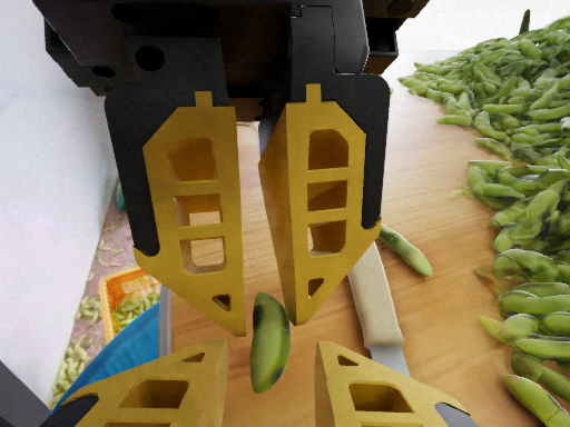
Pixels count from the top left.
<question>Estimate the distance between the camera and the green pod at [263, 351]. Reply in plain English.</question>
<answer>The green pod at [263, 351] sits 85 mm from the camera.</answer>
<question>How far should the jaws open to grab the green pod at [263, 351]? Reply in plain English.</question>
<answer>A gripper closing on the green pod at [263, 351] needs an opening of about 10 mm.</answer>
